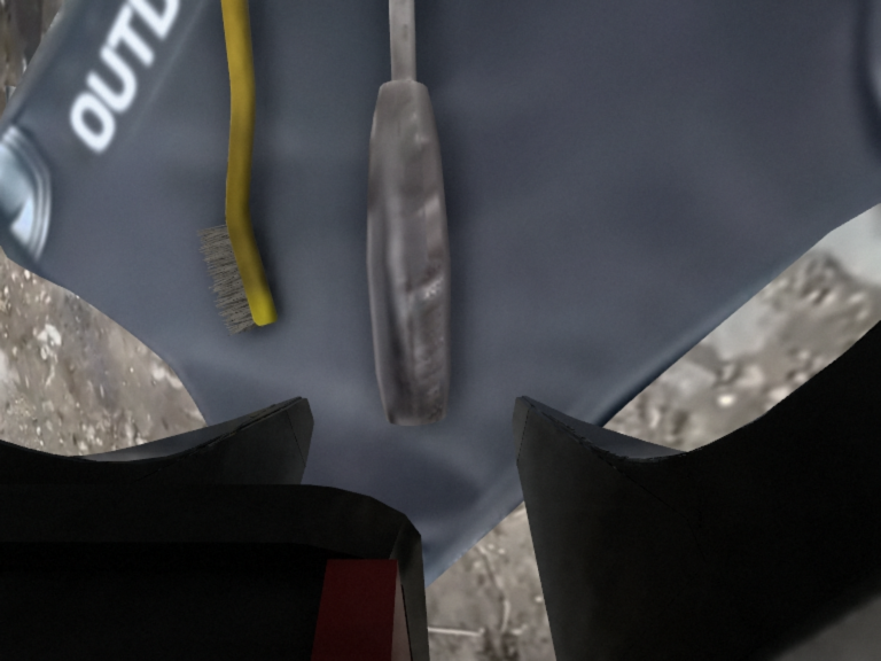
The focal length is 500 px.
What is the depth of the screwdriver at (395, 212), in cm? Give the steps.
Actual size ≈ 2.6 cm
Edge pixels: (367, 212), (446, 212)
Apparent size = 446 - 367 = 79 px
Depth = focal length * actual size / apparent size = 500 * 2.6 / 79 = 16.5 cm
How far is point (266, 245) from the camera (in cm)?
21.8
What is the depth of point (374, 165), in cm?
15.9
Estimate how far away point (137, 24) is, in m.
0.218
